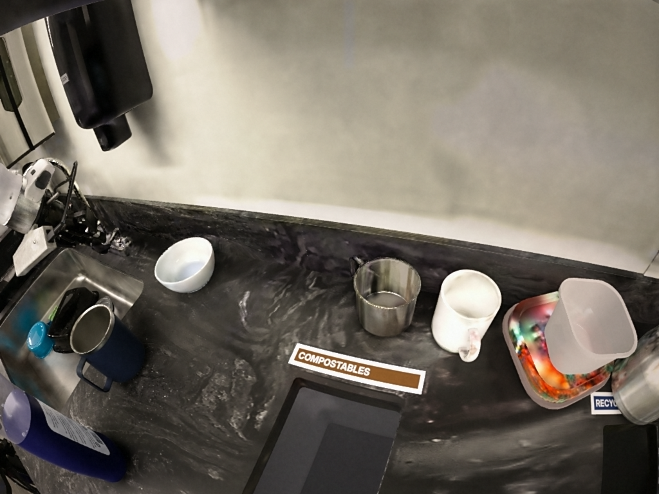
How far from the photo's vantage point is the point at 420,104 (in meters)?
0.276

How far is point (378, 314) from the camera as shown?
0.359m

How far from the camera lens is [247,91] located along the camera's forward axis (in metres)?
0.327

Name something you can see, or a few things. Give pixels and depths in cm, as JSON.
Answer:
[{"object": "translucent plastic tub", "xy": [593, 308], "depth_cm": 27.6}, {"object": "multicoloured container lid", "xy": [538, 370], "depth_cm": 27.2}, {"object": "metal container", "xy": [374, 285], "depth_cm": 44.2}, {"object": "dark blue cup", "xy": [102, 340], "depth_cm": 30.5}, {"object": "lidded plastic container", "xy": [539, 402], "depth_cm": 25.0}, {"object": "blue dish soap bottle", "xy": [100, 455], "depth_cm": 21.8}]

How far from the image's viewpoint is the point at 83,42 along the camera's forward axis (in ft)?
0.736

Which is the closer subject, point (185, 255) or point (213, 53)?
point (213, 53)

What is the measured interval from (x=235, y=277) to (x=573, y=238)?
0.541 m

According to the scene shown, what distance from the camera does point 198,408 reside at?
33.4cm

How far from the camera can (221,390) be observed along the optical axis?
354 mm

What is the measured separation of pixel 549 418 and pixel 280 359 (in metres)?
0.379

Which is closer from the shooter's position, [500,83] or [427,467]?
[500,83]

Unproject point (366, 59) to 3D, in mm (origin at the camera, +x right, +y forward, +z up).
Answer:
(38, 261, 193)

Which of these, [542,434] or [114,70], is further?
[114,70]

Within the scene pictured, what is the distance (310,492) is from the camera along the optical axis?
0.756m

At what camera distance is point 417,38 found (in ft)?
0.750

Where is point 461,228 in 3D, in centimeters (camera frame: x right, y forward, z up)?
(17.3, 36.3, 2.4)

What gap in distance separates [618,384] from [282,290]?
55.5 centimetres

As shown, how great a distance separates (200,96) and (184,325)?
357 mm
